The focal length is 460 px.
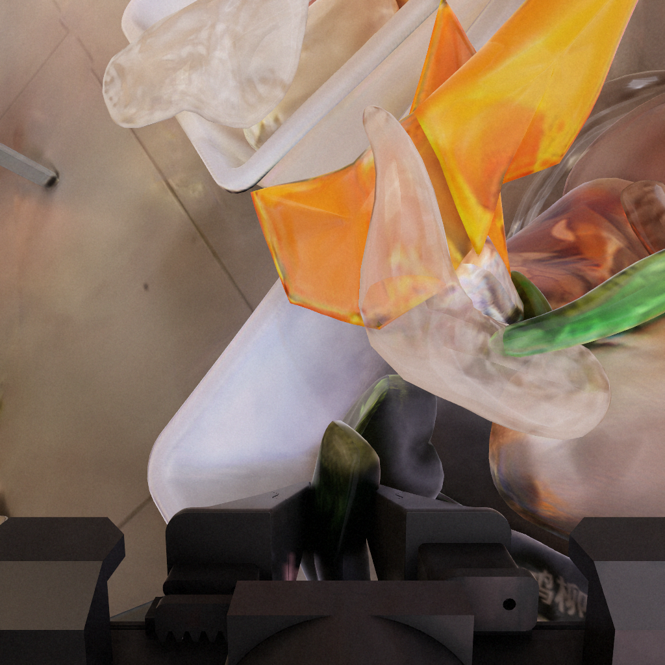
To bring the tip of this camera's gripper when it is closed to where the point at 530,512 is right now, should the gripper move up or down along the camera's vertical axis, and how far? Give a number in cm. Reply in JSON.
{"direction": "down", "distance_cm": 2.7}

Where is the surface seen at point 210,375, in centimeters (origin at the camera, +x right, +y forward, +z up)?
(-8.2, 30.8, -2.9)

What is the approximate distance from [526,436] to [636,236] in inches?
5.49

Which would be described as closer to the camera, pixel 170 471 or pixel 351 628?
pixel 351 628

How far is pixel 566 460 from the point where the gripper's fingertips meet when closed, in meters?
0.100

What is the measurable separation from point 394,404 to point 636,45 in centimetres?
33.1

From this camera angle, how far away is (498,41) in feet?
0.426

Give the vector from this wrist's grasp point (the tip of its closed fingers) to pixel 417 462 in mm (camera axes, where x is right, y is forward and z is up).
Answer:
(47, 76, -10)

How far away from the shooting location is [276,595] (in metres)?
0.094

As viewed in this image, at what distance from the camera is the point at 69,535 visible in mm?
112

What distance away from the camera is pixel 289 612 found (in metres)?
0.090

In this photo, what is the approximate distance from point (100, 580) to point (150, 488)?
22.2 centimetres

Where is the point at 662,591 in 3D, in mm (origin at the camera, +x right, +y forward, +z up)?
(71, 98, -55)

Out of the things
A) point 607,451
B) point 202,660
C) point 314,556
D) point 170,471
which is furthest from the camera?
point 170,471

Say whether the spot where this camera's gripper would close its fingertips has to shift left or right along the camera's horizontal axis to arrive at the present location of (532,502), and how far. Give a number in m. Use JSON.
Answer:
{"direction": "right", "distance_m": 0.097}

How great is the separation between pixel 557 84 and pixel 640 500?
0.603ft

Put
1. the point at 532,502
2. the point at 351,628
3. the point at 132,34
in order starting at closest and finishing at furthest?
the point at 351,628 < the point at 532,502 < the point at 132,34

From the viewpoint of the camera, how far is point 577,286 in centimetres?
20.4

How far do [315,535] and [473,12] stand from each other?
16.92 inches

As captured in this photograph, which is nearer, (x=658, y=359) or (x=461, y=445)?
(x=658, y=359)

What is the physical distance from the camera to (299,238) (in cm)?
18.7

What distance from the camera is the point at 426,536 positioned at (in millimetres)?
125

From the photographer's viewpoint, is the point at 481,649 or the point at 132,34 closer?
the point at 481,649

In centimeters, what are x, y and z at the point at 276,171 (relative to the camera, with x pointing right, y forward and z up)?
(-4.9, 40.7, 14.3)

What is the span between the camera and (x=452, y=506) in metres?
0.129

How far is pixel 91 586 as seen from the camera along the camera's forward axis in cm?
9.9

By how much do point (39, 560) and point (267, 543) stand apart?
0.175 feet
